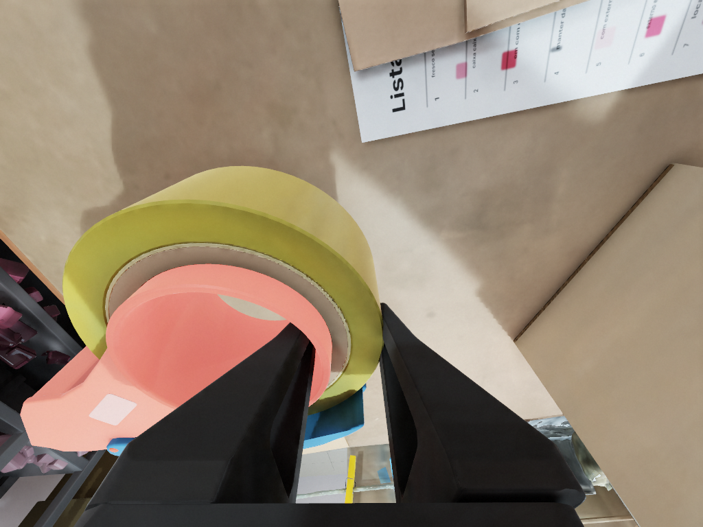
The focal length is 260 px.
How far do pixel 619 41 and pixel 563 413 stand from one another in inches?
9.43

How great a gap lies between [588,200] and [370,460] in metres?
0.493

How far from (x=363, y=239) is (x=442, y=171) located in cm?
9.4

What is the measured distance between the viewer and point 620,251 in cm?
18.6

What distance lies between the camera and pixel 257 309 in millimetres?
233

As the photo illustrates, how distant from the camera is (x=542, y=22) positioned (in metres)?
0.132

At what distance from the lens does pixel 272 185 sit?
0.091 meters

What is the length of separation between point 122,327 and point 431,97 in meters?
0.180

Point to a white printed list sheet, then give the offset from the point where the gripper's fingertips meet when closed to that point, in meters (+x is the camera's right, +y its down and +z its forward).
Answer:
(417,98), offset (0.040, -0.118, 0.032)

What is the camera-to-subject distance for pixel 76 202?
180mm

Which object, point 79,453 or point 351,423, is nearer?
point 351,423

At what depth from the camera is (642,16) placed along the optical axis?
13.1 cm

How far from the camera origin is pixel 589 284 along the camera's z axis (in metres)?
0.201

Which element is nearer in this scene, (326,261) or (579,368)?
(326,261)

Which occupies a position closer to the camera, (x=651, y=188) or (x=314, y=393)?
(x=314, y=393)

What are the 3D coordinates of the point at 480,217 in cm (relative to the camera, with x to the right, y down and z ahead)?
(9.6, -3.4, 19.0)

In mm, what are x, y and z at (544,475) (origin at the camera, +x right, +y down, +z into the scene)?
(28, 31, 38)

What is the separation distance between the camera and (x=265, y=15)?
0.131 meters
